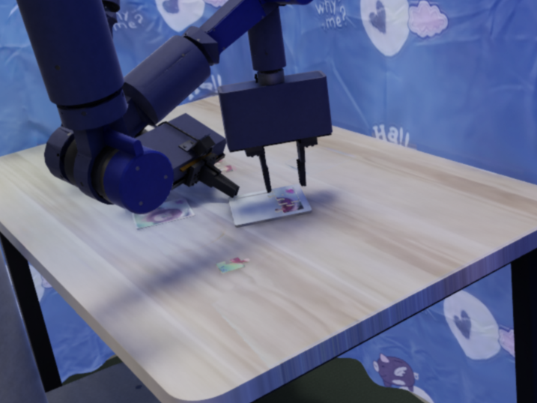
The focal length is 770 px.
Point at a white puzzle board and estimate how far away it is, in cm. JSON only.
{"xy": [248, 206], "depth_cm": 113.5}
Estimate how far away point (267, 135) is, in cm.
107.7
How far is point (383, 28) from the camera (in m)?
1.279
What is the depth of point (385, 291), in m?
0.866
